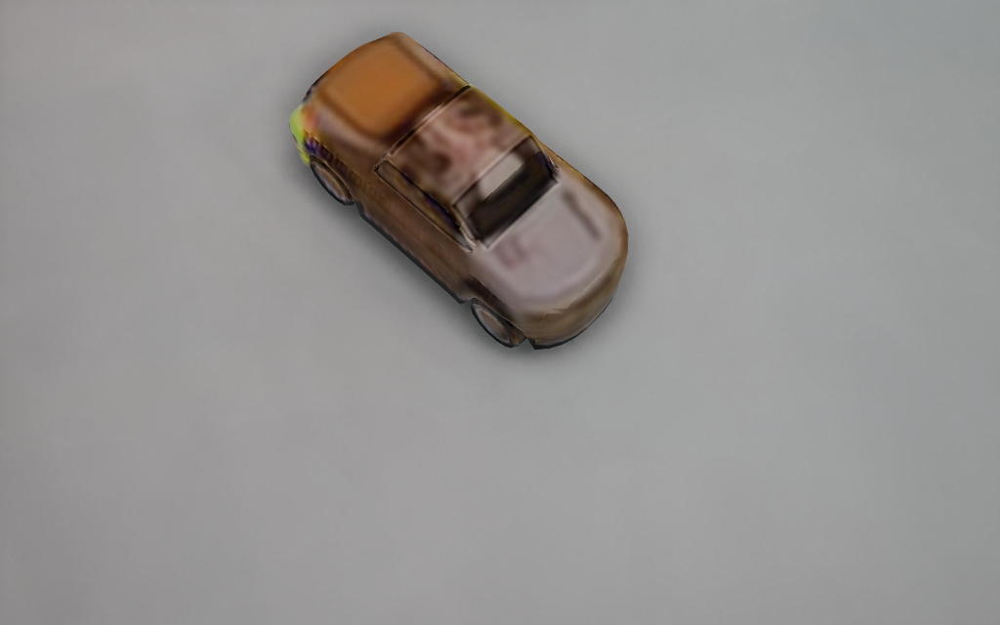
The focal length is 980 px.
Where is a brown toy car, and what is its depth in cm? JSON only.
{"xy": [535, 270], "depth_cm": 15.7}
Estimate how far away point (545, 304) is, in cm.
15.7
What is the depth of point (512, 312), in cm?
15.7
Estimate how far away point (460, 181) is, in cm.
15.5
